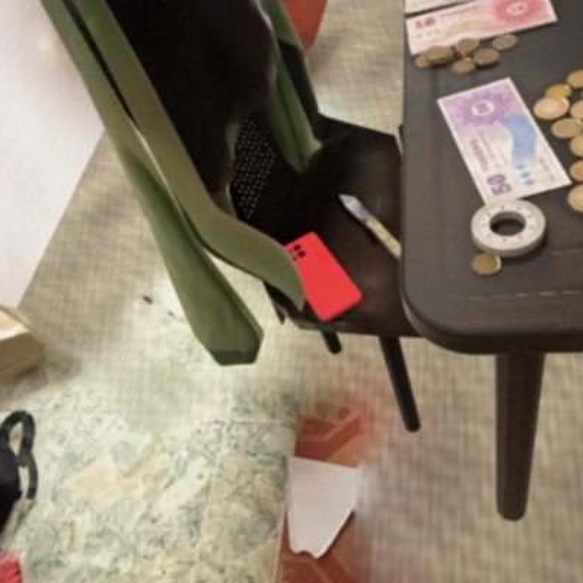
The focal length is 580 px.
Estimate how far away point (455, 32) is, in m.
0.601
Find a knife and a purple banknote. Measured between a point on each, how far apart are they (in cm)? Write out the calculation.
Knife: pixel (395, 247), depth ~ 88.4 cm
Purple banknote: pixel (502, 147), depth ~ 49.4 cm
Offset across the image ~ 4.8 cm
Depth offset = 88.4 - 49.4 = 39.0 cm
Total distance = sqrt(offset across the image**2 + depth offset**2) = sqrt(4.8**2 + 39.0**2) = 39.3 cm
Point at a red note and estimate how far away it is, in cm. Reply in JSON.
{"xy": [475, 21], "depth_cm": 60.1}
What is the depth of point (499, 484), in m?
0.884
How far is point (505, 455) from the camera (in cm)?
77.1
